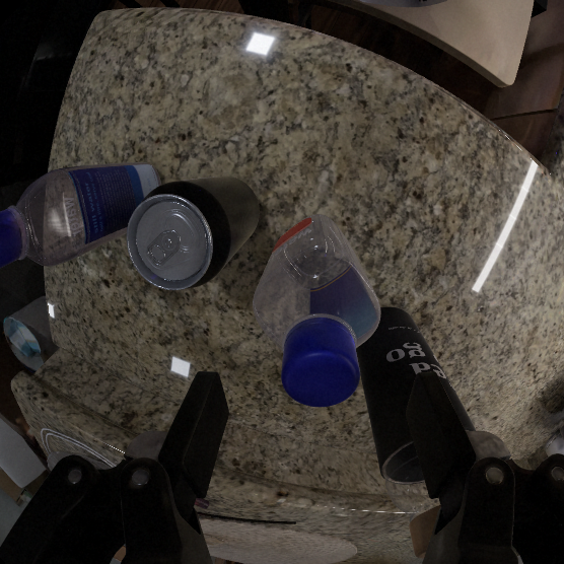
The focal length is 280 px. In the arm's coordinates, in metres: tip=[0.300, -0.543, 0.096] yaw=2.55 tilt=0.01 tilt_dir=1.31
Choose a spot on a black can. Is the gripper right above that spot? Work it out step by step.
Black can: pixel (209, 222)
Spot straight below the gripper: (315, 378)
Offset right in the image ≈ -0.055 m
Offset up in the image ≈ 0.045 m
Image right, in the arm's axes = (cos(yaw), sin(yaw)) = (cos(2.55), sin(2.55)) = (-0.830, 0.558)
Image up, in the arm's axes = (-sin(yaw), cos(yaw)) = (-0.558, -0.830)
Move = offset right * image right + offset up * image up = -0.055 * (-0.830, 0.558) + 0.045 * (-0.558, -0.830) = (0.021, -0.068) m
Goal = tip + move = (0.300, -0.543) + (0.021, -0.068) = (0.321, -0.611) m
Distance to move = sqrt(0.021^2 + (-0.068)^2) = 0.071 m
Lined up (within 0.02 m)? 0.071 >= 0.02, so no
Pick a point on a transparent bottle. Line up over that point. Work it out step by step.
Transparent bottle: pixel (74, 199)
Spot straight below the gripper: (315, 378)
Offset right in the image ≈ -0.142 m
Offset up in the image ≈ 0.070 m
Image right, in the arm's axes = (cos(yaw), sin(yaw)) = (cos(2.55), sin(2.55)) = (-0.830, 0.558)
Image up, in the arm's axes = (-sin(yaw), cos(yaw)) = (-0.558, -0.830)
Move = offset right * image right + offset up * image up = -0.142 * (-0.830, 0.558) + 0.070 * (-0.558, -0.830) = (0.079, -0.137) m
Goal = tip + move = (0.300, -0.543) + (0.079, -0.137) = (0.379, -0.680) m
Distance to move = sqrt(0.079^2 + (-0.137)^2) = 0.158 m
Lined up before the move (within 0.02 m)? 0.158 >= 0.02, so no
